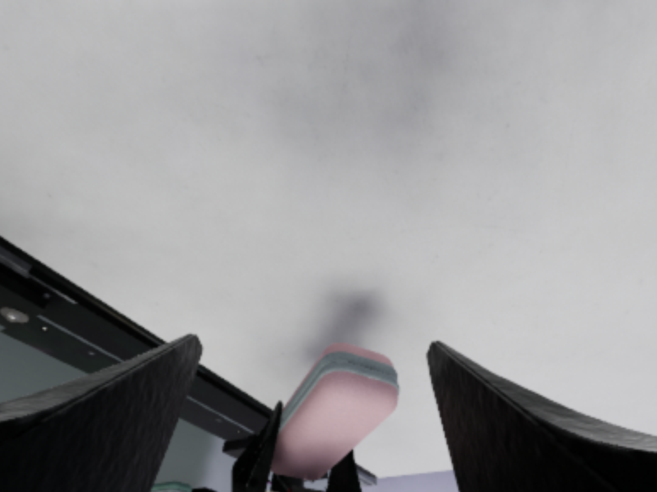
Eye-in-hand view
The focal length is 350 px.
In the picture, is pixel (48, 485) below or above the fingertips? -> Below
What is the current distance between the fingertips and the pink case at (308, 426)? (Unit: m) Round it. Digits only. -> 0.19
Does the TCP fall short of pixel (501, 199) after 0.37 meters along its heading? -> No
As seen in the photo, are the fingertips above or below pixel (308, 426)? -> Above
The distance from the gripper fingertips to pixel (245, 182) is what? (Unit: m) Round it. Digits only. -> 0.17
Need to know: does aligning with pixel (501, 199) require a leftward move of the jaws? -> No
